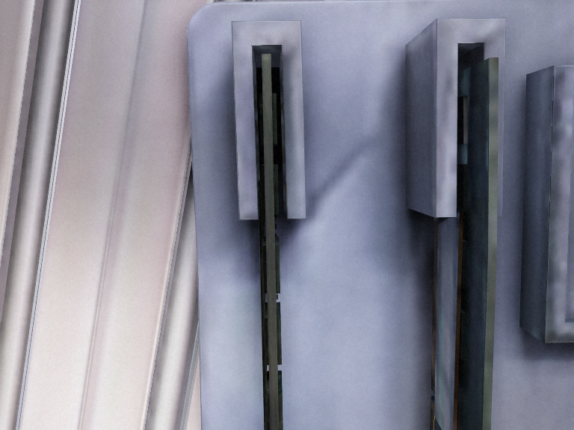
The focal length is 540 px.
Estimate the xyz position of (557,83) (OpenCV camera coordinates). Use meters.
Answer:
(0.054, -0.026, 0.107)

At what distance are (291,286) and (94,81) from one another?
65 mm

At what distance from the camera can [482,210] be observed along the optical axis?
0.093 metres

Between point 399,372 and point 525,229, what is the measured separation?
0.142 feet

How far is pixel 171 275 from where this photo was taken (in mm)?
130

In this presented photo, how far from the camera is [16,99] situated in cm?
12.3

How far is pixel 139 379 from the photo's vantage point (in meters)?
0.131

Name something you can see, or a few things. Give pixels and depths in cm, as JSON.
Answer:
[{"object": "ram stick", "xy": [274, 319], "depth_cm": 9.2}]

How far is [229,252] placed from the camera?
121 millimetres

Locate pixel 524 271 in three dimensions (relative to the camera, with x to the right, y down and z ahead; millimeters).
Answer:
(54, 13, 121)

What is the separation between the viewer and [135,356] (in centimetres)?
13.0

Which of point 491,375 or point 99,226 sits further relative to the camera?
point 99,226

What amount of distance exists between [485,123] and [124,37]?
81 mm

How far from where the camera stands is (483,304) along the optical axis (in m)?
0.093

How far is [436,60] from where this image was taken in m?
0.095

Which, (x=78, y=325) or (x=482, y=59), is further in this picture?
(x=78, y=325)

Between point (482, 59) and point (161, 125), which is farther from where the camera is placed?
point (161, 125)
